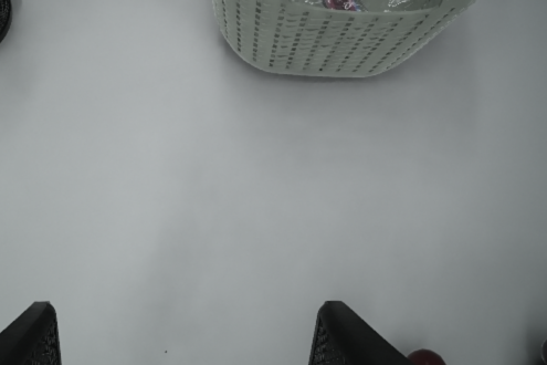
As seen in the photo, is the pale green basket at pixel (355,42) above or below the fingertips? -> above
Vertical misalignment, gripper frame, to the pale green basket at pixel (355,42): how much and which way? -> up 0.041 m
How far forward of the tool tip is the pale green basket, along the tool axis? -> 0.214 m
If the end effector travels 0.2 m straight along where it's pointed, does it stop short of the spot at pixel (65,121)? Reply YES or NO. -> YES
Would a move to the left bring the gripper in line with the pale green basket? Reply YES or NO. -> NO
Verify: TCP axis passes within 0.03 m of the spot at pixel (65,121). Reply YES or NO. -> NO
